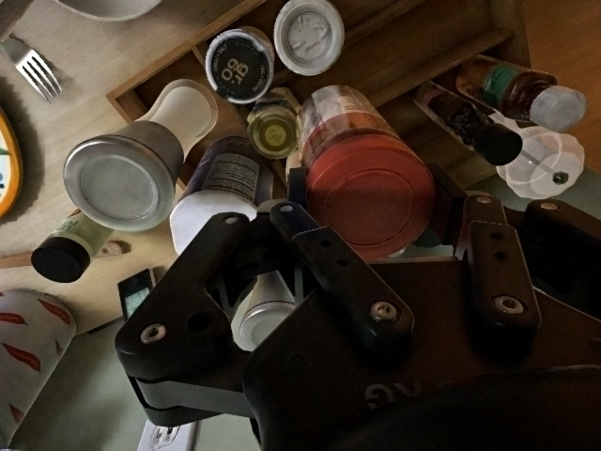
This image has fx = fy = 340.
The dark glass container at column 464, row 130 is located 0.16 m from the end effector's fingertips.
The white grinder at column 185, row 117 is located 0.19 m from the end effector's fingertips.
